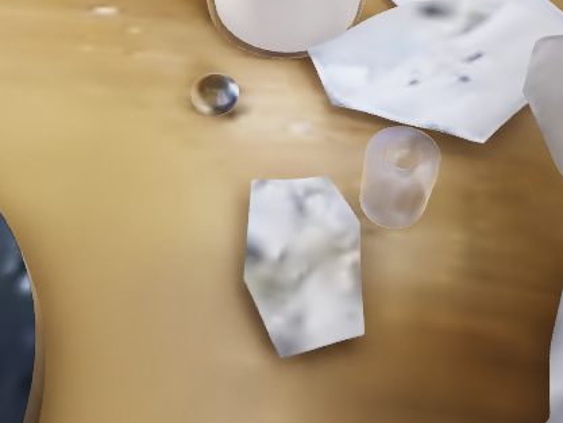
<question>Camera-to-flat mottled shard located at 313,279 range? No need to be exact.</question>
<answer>Its depth is about 26 centimetres.</answer>
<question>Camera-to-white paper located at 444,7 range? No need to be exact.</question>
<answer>Its depth is about 34 centimetres.</answer>
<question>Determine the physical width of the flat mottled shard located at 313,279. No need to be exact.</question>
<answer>Approximately 4 centimetres.</answer>
